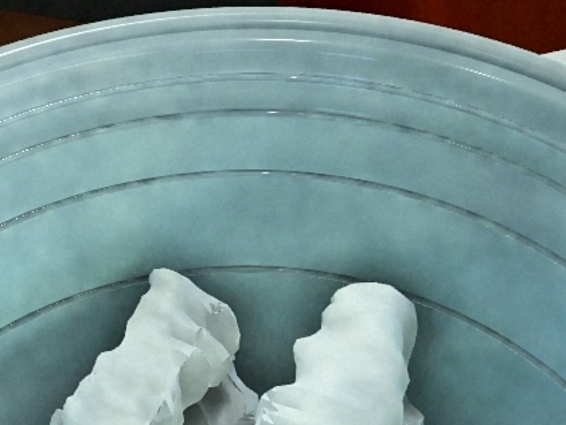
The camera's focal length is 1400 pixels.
**Question:** How far off is pixel (547, 96) from whoever took this picture?
a: 27.8 cm b: 13.8 cm
**Answer:** b

**Question:** How far away does pixel (538, 343) sit from the point where this was shot?
a: 43.6 cm b: 30.4 cm c: 14.8 cm d: 21.3 cm
**Answer:** c

**Question:** I need to know: is pixel (559, 167) over 8 cm from the camera?
a: Yes b: No
**Answer:** a

**Question:** Measure how far pixel (547, 96) and pixel (127, 124) are from each other.
a: 8.4 cm b: 4.2 cm c: 2.1 cm d: 1.1 cm
**Answer:** b

**Question:** Pixel (440, 249): less than 8 cm from camera?
a: No b: Yes
**Answer:** a

